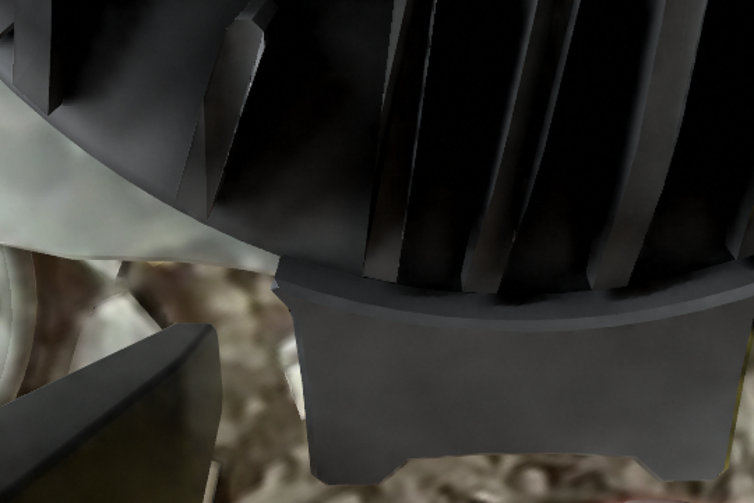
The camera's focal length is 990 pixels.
Input: how do i move the hand so it points straight at the point at column 105, row 250, left/right and up/down
Output: 49 mm to the left and 9 mm up
Input: Robot, how far up or down in your own frame do you need to shift to line up with the point at column 17, row 123?
Output: 25 mm up
Input: In 3D, how far are the fingertips from the point at column 131, row 327?
Output: Roughly 89 mm
Input: teleop check: sideways distance from claw to the point at column 17, row 123?
Output: 57 mm to the left
Input: Along the gripper's pointing direction, would the point at column 105, row 250 lie beyond a 30 mm advance?
Output: No
